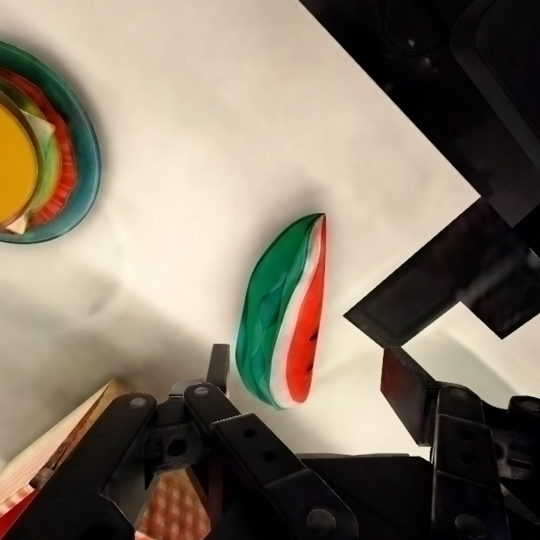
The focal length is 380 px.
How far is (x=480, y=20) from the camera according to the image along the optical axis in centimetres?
18.2

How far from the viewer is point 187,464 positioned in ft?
0.363

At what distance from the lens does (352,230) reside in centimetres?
22.3

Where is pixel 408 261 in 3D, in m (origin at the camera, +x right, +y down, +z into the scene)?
(0.084, -0.005, 0.235)

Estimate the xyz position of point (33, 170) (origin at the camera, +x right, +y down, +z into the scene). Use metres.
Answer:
(-0.098, -0.041, 0.150)

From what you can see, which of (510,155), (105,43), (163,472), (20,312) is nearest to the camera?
(163,472)

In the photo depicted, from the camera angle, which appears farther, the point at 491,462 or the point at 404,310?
the point at 404,310

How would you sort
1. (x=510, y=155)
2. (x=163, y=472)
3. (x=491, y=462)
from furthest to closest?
(x=510, y=155) > (x=163, y=472) > (x=491, y=462)

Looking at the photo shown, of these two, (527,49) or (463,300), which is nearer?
(527,49)

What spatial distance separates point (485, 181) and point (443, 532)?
1.124 meters

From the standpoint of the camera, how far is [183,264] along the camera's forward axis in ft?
0.739

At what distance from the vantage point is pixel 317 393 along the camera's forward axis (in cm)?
28.1

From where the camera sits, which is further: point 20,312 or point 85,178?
point 20,312

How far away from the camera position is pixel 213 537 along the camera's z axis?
0.226ft

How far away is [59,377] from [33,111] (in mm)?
182

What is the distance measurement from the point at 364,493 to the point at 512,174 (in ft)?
3.773

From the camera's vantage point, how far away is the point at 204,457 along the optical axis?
112mm

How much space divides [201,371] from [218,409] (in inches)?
6.59

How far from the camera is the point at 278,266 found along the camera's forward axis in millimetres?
191

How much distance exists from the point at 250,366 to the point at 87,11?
0.193 metres

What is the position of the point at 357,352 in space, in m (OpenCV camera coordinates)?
(0.060, 0.057, 0.265)

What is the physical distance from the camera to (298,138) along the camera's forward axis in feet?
0.647

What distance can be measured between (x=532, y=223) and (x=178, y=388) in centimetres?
33.2
